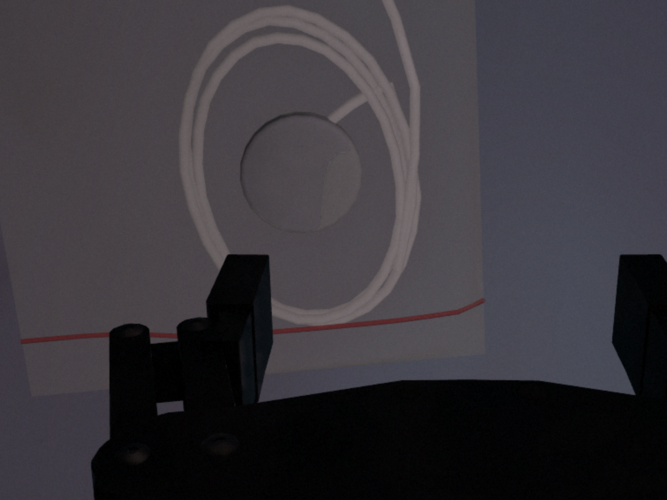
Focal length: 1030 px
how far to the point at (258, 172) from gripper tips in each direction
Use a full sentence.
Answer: In gripper coordinates, the offset from the fingertips to the point at (258, 172) is 1.6 inches left, 0.2 inches up and 2.4 inches forward.
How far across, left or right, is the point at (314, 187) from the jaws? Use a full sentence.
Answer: The sideways correction needed to align the end effector with the point at (314, 187) is 1.1 inches left.
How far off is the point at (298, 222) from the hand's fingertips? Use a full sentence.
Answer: Measured from the fingertips, the point at (298, 222) is 2.7 inches away.
